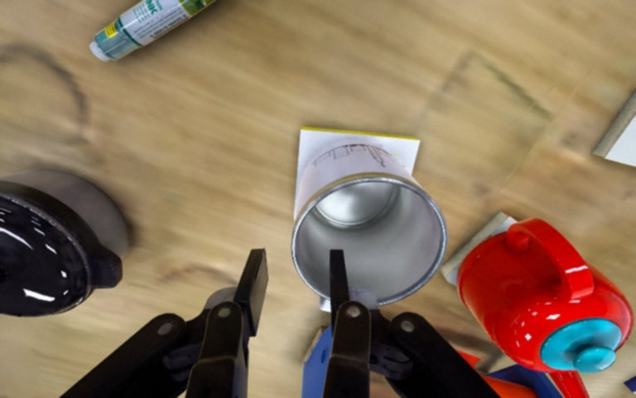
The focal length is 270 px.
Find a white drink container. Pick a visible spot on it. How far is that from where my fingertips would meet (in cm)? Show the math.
Where the fingertips would meet: pixel (298, 261), depth ≈ 14.3 cm
White drink container: pixel (365, 188), depth ≈ 23.1 cm
Forward = object depth − fingertip depth = 23.1 − 14.3 = 8.8 cm
Right of the fingertips ≈ 5.2 cm
Down from the fingertips ≈ -4.2 cm
Straight-line distance = √(forward² + right² + down²) = √(8.8² + 5.2² + (-4.2)²) = 11.1 cm
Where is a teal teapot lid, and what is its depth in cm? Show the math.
Position in the image: (567, 351)
Edges: (576, 370), (584, 318)
Apparent size = √((584 − 576)² + (370 − 318)²) = 53 px
Real size ≈ 3.9 cm
Depth = focal length × real size / apparent size = 270 × 3.9 / 53 = 19.9 cm
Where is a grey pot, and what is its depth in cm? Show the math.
Position in the image: (100, 237)
Edges: (38, 168), (118, 284)
Apparent size = √((118 − 38)² + (284 − 168)²) = 141 px
Real size ≈ 12.3 cm
Depth = focal length × real size / apparent size = 270 × 12.3 / 141 = 23.6 cm
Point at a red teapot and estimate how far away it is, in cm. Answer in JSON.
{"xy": [532, 299], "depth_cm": 20.0}
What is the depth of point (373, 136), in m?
0.22
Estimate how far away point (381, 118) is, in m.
0.23
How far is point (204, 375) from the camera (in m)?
0.07
